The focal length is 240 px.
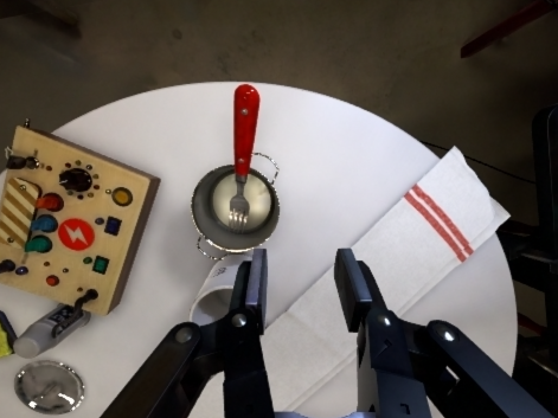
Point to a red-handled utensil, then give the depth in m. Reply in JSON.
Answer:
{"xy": [242, 143], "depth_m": 0.209}

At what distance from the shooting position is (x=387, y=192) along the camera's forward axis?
0.330 m

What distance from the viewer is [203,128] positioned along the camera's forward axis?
0.998ft

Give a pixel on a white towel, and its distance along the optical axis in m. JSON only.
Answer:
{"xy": [403, 233], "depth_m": 0.336}

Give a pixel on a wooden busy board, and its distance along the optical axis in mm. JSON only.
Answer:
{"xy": [95, 232], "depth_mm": 285}

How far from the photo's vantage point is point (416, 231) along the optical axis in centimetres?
33.6

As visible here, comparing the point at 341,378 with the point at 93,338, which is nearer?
the point at 93,338

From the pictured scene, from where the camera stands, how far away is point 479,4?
39.17 inches

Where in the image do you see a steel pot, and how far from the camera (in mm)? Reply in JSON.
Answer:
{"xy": [205, 220], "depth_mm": 284}

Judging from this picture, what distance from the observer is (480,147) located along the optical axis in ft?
3.544

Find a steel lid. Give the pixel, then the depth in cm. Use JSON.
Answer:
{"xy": [52, 398], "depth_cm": 34.2}

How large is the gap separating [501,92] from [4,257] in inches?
63.20

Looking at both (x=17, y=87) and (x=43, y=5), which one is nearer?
(x=43, y=5)

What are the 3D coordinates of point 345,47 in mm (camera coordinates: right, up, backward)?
(265, 639, -989)

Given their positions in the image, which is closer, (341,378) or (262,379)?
(262,379)

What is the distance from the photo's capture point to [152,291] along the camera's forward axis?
1.086 ft

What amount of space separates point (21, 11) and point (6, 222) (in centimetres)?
115.0

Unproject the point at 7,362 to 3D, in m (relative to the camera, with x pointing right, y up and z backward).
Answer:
(-0.402, -0.230, -0.334)

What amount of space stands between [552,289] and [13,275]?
74.7 cm

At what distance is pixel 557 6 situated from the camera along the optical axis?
0.431 m

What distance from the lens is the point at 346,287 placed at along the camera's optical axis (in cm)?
10.5

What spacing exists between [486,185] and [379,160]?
114.5cm
